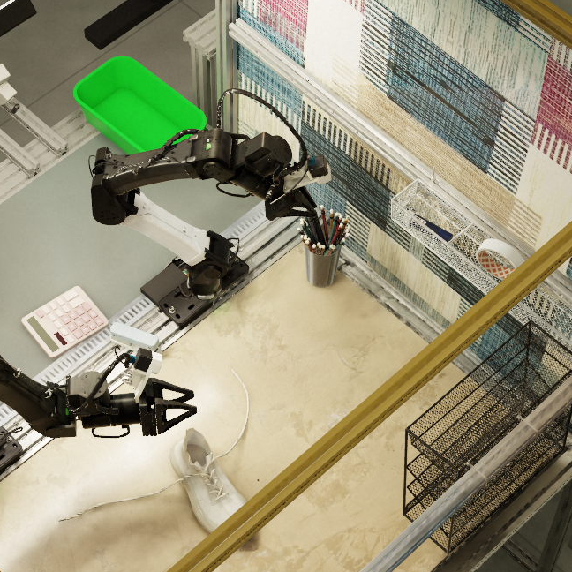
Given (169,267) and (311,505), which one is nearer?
(311,505)

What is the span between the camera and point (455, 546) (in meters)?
3.008

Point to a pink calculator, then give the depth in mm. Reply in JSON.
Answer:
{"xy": [69, 329], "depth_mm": 3346}

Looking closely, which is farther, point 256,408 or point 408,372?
point 256,408

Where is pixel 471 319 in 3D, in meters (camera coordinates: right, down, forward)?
(0.251, 0.046, 2.237)

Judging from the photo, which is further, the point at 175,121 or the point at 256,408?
the point at 175,121

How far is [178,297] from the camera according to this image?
11.074 feet

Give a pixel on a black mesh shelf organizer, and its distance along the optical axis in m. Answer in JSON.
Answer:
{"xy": [470, 464], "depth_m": 2.769}

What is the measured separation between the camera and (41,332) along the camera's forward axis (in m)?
3.341

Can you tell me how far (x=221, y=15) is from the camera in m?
3.291

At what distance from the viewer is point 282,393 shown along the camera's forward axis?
10.772 feet

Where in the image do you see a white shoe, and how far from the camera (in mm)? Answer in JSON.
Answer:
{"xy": [191, 455], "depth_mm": 3181}

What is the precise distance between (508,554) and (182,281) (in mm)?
1024

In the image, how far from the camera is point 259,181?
10.045 feet

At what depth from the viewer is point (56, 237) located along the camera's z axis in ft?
11.452

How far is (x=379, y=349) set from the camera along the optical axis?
3.346 metres

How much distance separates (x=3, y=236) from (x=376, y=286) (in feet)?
2.605

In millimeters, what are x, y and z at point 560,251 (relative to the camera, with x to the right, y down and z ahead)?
(379, -48, 2293)

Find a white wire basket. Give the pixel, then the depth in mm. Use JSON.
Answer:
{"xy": [417, 220], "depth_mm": 3045}

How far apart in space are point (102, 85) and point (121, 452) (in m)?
0.906

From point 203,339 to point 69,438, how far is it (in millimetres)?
345
